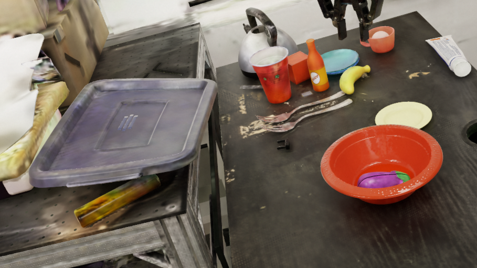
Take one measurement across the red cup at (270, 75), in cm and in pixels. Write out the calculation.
True span ≈ 11.4 cm
Edges: (268, 47), (272, 103)
Apparent span = √((272 − 268)² + (103 − 47)²) = 56 px
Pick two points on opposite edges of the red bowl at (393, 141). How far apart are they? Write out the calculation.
True span ≈ 17.3 cm
Edges: (320, 164), (441, 164)
Apparent span = 441 − 320 = 121 px
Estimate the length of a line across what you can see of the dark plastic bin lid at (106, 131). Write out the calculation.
True span ≈ 26.7 cm
Edges: (49, 134), (206, 127)
Apparent span = √((206 − 49)² + (134 − 127)²) = 157 px
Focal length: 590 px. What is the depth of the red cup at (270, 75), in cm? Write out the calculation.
Depth = focal length × true span / apparent span = 590 × 11.4 / 56 = 120.1 cm
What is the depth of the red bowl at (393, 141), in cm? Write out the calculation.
Depth = focal length × true span / apparent span = 590 × 17.3 / 121 = 84.4 cm
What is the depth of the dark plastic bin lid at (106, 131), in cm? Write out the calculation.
Depth = focal length × true span / apparent span = 590 × 26.7 / 157 = 100.3 cm
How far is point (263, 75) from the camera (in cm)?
115.3
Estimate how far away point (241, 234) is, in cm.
88.5
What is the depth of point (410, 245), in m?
0.776
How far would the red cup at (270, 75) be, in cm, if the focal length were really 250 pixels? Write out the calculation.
Depth = focal length × true span / apparent span = 250 × 11.4 / 56 = 50.9 cm
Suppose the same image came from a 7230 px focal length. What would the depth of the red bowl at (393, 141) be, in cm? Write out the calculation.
Depth = focal length × true span / apparent span = 7230 × 17.3 / 121 = 1033.7 cm
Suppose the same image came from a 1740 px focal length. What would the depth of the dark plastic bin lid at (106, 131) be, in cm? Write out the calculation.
Depth = focal length × true span / apparent span = 1740 × 26.7 / 157 = 295.9 cm
